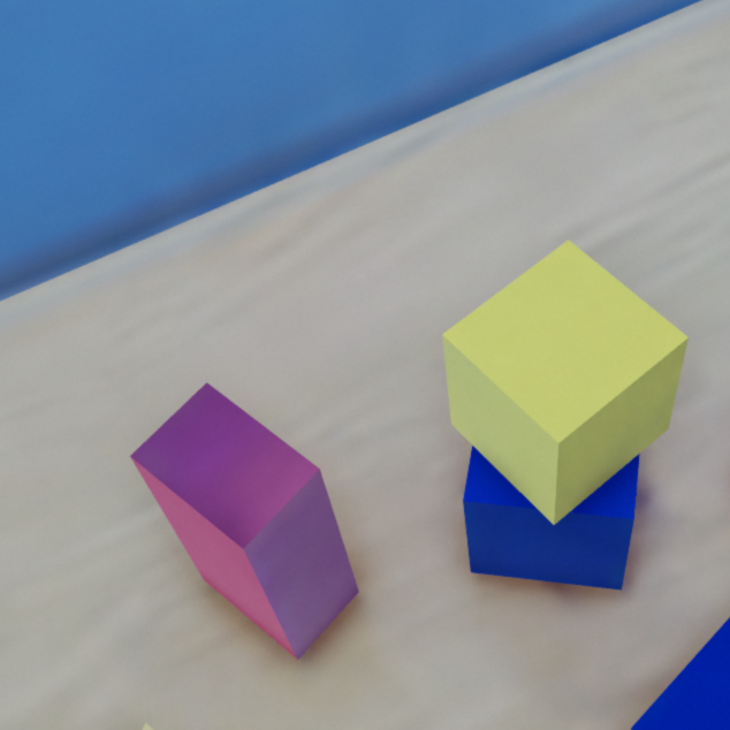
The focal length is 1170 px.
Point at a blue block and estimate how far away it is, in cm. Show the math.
Position in the image: (607, 529)
Edge pixels: (464, 507), (633, 522)
Apparent size = √((633 − 464)² + (522 − 507)²) = 170 px
Real size ≈ 3.0 cm
Depth = focal length × real size / apparent size = 1170 × 3.0 / 170 = 20.6 cm
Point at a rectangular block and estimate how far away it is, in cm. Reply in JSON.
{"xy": [276, 555], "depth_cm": 19.4}
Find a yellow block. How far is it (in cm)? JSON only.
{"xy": [563, 389], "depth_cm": 18.3}
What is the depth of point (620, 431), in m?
0.194
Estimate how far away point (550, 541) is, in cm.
21.6
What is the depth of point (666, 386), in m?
0.194
